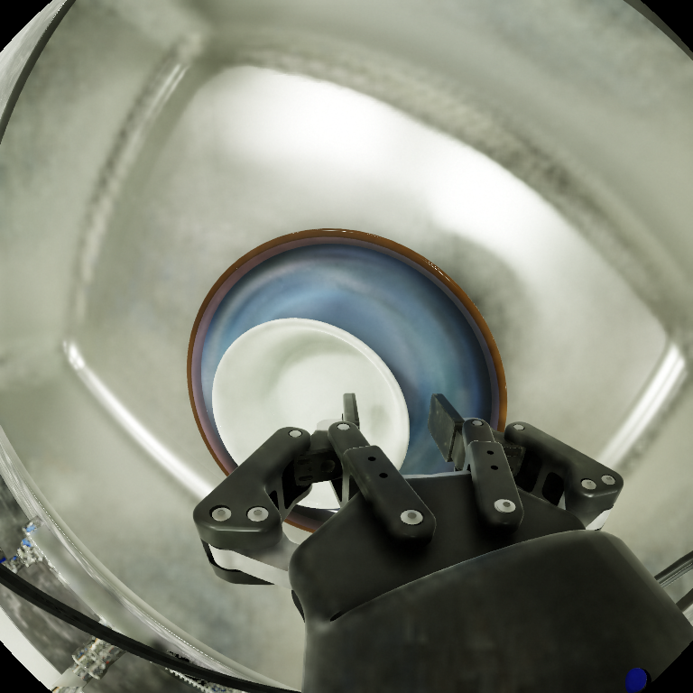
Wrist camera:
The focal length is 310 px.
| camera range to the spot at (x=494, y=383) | 16.4 cm |
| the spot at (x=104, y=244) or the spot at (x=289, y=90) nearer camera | the spot at (x=289, y=90) |
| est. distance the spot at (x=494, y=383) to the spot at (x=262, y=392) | 15.0 cm |
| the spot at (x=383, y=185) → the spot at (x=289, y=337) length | 11.4 cm |
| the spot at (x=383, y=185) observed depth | 17.9 cm |
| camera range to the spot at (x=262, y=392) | 21.0 cm |
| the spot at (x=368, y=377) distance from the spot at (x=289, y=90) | 21.6 cm |
